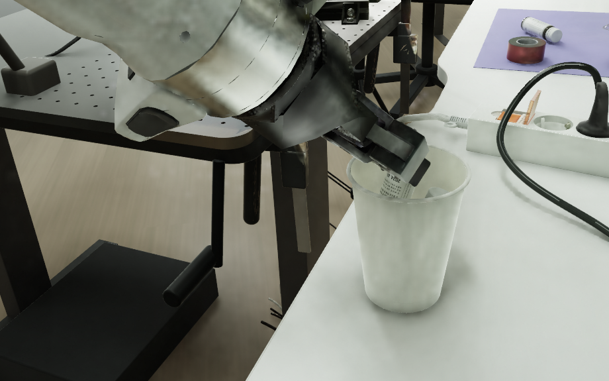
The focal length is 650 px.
Looking through the camera, the black cable at x=551, y=197 is about 59.7 centimeters away.
The estimated depth of the white power cable at x=415, y=118 from the camera is 77.9 centimeters.
The z-distance from the camera to the white vial at x=549, y=34 is 101.5 centimeters.
Seen from the camera, the spot at pixel x=227, y=277 lies at a depth of 175.4 centimeters.
